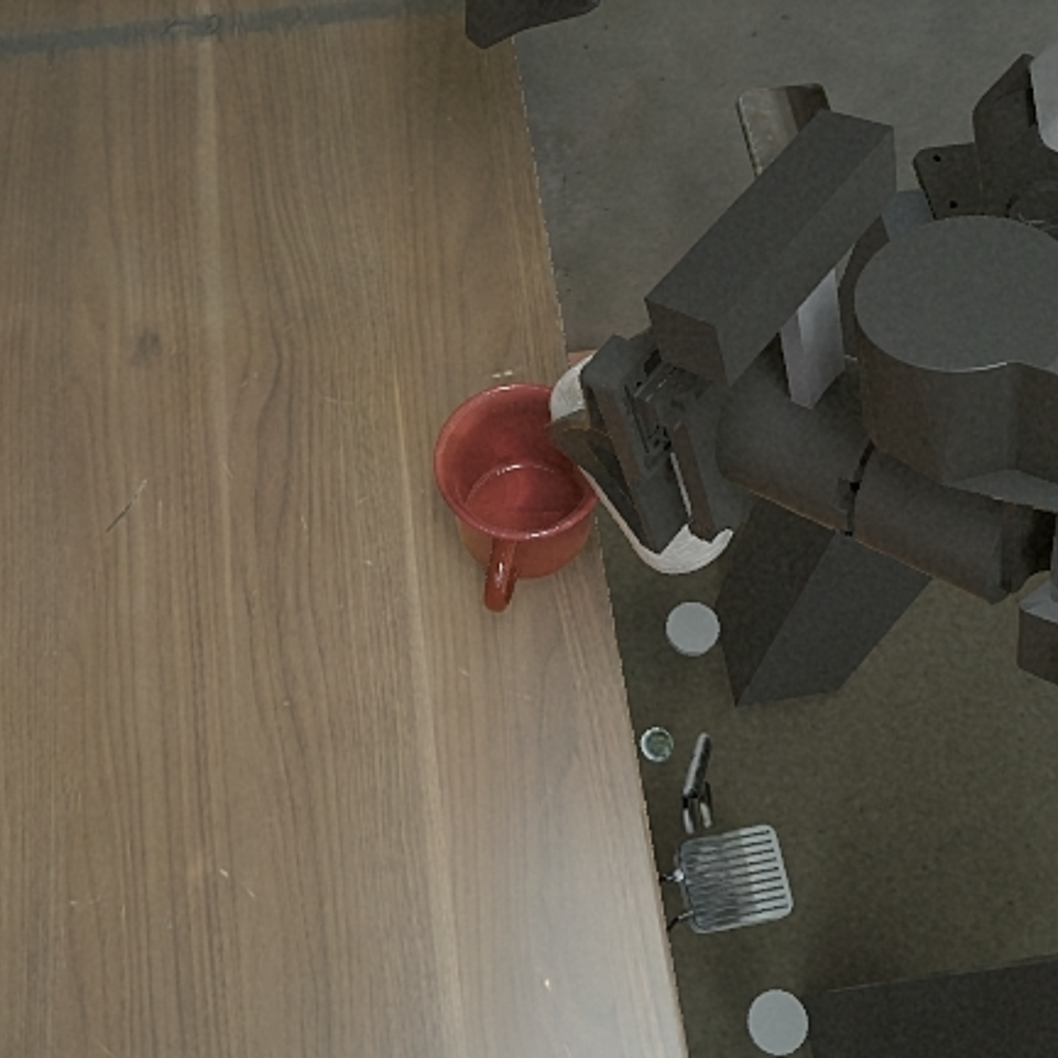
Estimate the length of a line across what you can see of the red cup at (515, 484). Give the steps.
Physical size ≈ 11.4 cm
Edges: (479, 392), (550, 575)
Size in pixels = √((550 − 479)² + (575 − 392)²) = 196 px
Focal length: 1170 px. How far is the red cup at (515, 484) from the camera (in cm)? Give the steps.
Distance = focal length × physical size / size in pixels = 1170 × 11.4 / 196 = 68.1 cm
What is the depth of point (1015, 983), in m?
0.76
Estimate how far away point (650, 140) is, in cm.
133.9
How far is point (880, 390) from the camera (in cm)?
31.9
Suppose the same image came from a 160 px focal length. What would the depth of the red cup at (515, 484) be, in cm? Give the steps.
Distance = focal length × physical size / size in pixels = 160 × 11.4 / 196 = 9.3 cm
